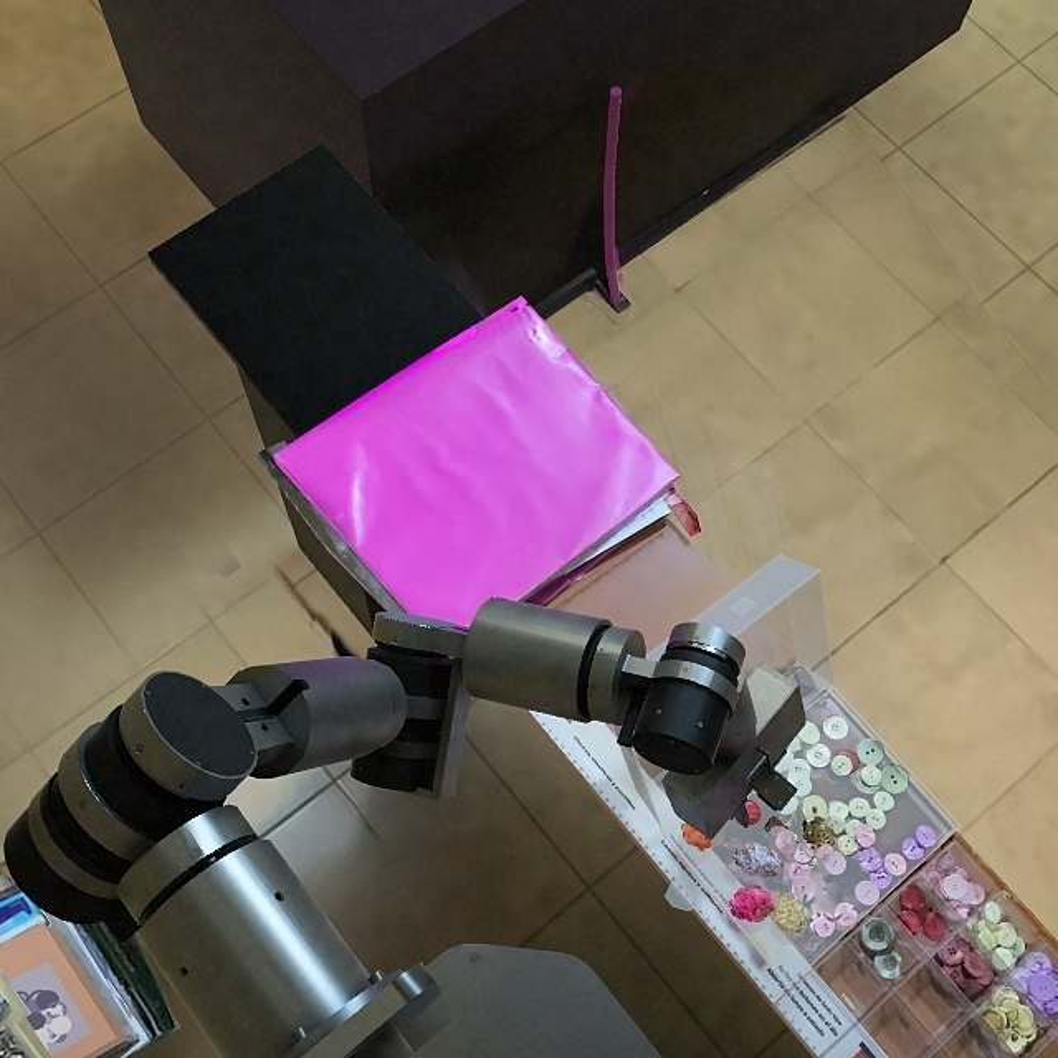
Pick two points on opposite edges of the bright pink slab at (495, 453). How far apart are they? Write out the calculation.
Actual size: about 32.1 cm
Opposite edges: (357, 556), (596, 380)
Size in pixels = sqrt((596 - 357)^2 + (556 - 380)^2) = 297 px
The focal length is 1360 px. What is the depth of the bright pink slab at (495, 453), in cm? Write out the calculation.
Depth = focal length * actual size / size in pixels = 1360 * 32.1 / 297 = 147.0 cm
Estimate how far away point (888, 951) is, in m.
1.313
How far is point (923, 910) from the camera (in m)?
1.329
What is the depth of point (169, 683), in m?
0.910
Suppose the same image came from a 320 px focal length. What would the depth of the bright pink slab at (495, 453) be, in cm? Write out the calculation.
Depth = focal length * actual size / size in pixels = 320 * 32.1 / 297 = 34.6 cm
